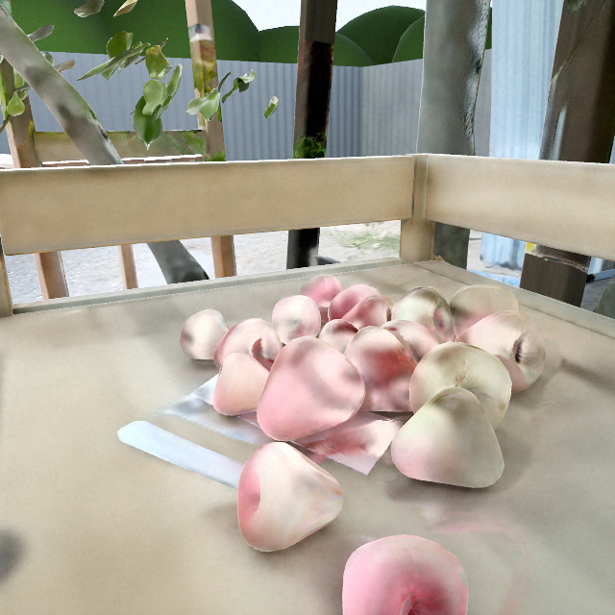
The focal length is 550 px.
Is the fruit @ (238,369) less than 4.6 inches from the camera? Answer yes or no.

no

Tell me the distance between the camera and the spot at (407,440). Answer in inches.

7.9

how far away is the flat white strip @ (145,439) from the camera in this shot
Answer in inches.

9.2

Guess how far the spot at (162,297) is from the lens. Answer in inches.

17.4

Distance of the spot at (367,335) from the lens, in inches?

9.7

Is it the case that the spot at (379,335) lies farther from the camera than the spot at (263,195)? Answer yes or no.

no

From where this photo was taken, how far away is the spot at (219,597), in inches?

6.3

